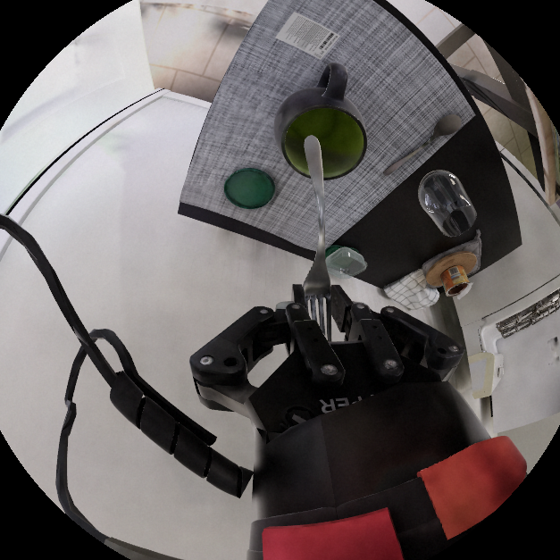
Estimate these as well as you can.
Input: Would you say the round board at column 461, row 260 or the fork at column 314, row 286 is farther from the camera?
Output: the round board
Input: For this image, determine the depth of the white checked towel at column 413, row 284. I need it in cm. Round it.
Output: 61 cm
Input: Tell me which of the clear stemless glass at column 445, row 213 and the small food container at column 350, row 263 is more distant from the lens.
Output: the small food container
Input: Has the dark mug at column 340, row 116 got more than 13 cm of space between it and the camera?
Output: yes
